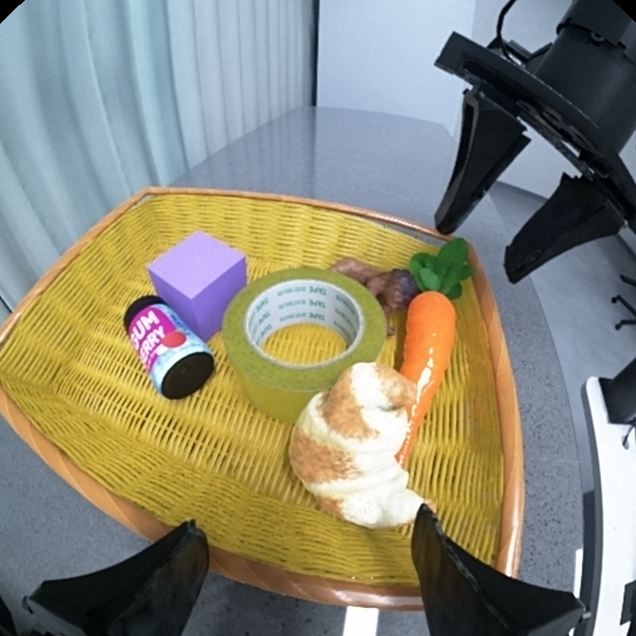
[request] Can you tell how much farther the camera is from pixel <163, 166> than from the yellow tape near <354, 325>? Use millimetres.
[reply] 275
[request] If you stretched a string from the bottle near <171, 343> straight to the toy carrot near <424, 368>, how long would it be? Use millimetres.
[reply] 166
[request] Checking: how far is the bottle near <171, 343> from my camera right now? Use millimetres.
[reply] 179
